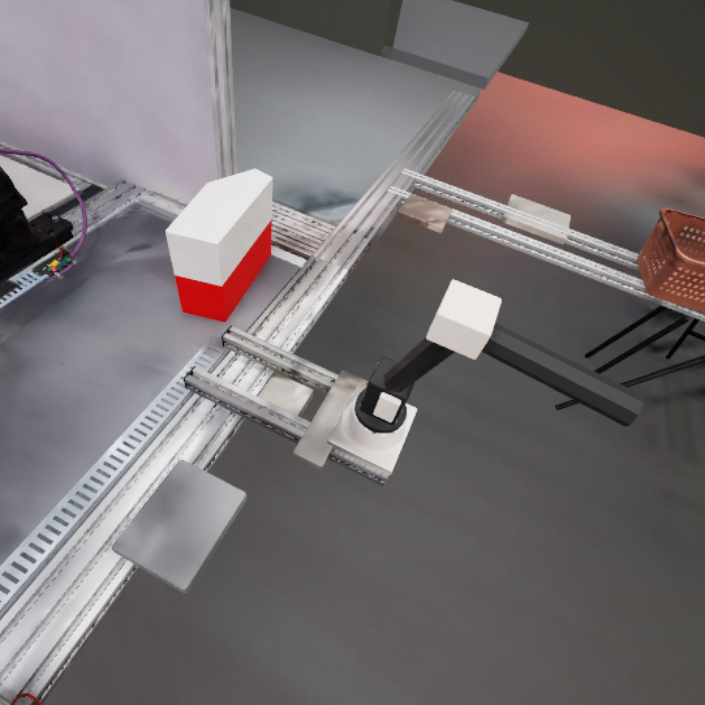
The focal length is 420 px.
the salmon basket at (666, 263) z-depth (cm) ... 102
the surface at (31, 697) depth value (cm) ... 41
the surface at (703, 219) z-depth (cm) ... 111
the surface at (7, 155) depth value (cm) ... 107
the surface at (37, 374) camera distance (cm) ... 65
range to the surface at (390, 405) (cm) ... 55
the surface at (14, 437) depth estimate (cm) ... 59
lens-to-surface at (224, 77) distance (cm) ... 75
